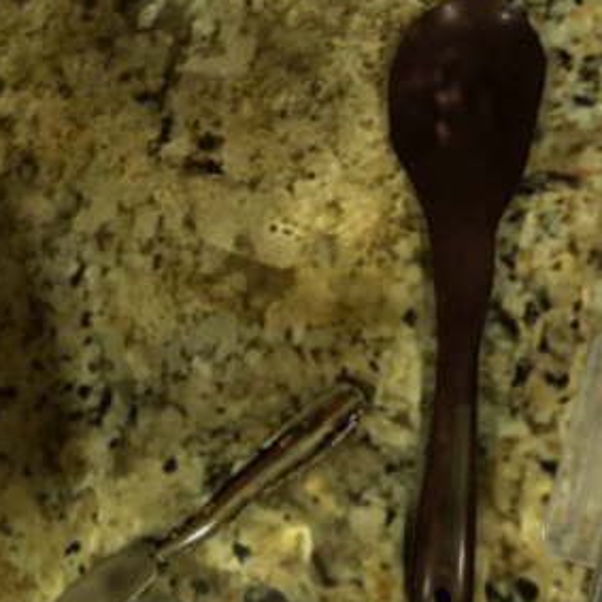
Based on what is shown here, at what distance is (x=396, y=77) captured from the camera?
0.212 metres

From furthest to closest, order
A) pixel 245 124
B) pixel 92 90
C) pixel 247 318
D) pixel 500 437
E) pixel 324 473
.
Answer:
pixel 92 90 → pixel 245 124 → pixel 247 318 → pixel 324 473 → pixel 500 437

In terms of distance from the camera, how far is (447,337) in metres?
0.178

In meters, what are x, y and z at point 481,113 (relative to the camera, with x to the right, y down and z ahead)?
(0.079, -0.081, 0.205)

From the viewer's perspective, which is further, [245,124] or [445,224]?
[245,124]

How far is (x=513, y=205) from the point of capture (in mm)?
195

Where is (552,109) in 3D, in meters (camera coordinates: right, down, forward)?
(0.107, -0.081, 0.198)

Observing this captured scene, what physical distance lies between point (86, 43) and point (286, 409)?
23.4 centimetres

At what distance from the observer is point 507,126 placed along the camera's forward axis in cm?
19.7

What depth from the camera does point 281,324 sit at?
221mm

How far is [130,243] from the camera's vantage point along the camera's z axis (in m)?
0.258

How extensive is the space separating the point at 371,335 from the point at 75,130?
0.652 ft

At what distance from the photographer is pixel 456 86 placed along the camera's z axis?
21.1cm

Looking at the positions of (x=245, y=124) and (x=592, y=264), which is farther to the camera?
(x=245, y=124)

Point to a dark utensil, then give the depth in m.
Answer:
(471, 171), 0.199 m

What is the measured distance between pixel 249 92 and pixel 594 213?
171mm

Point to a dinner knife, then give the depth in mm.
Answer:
[122,586], 219 mm

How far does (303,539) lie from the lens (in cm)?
19.9

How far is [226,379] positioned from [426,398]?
90mm
